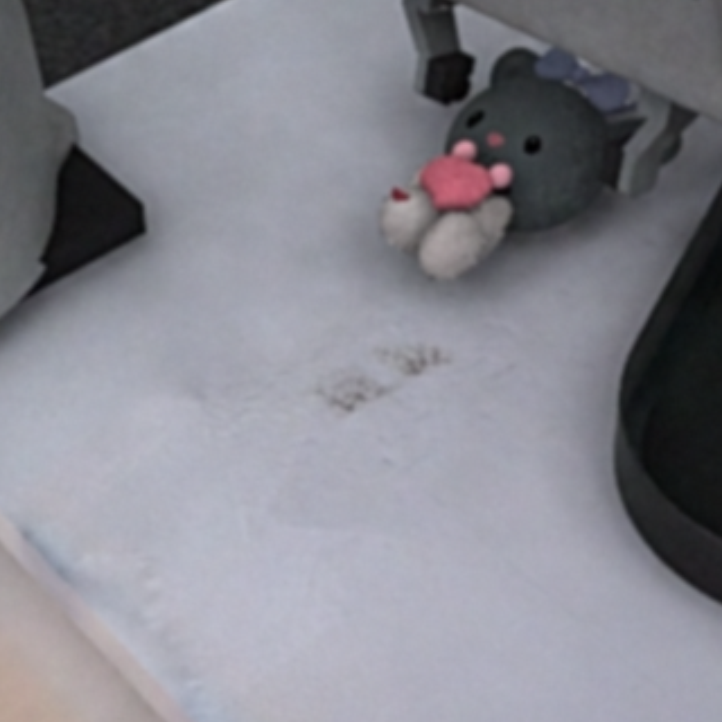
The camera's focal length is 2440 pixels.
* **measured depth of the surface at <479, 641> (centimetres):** 80.6
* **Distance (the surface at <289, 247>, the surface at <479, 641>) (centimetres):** 20.0
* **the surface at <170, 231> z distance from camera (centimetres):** 94.4
